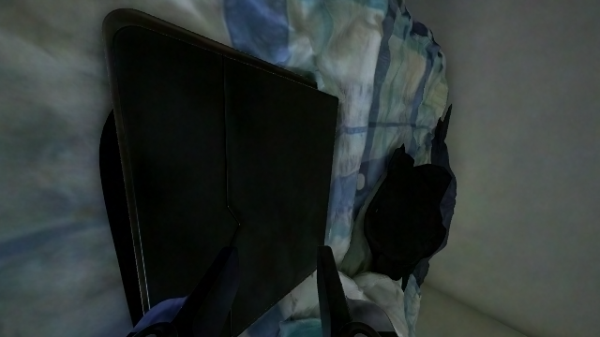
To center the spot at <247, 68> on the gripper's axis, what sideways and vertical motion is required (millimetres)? left: 33 mm, up: 117 mm
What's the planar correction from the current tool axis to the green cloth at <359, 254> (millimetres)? right: 128 mm, down: 166 mm
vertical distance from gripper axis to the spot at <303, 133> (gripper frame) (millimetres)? up: 66 mm
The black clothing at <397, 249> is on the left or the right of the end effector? right
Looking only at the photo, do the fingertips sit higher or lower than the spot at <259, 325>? higher
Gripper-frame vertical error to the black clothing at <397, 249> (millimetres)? down: 167 mm
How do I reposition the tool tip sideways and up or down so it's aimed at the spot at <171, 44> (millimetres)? left: 68 mm, up: 118 mm
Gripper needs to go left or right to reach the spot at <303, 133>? right
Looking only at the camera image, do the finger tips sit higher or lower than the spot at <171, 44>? lower
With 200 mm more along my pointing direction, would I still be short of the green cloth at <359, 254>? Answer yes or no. yes
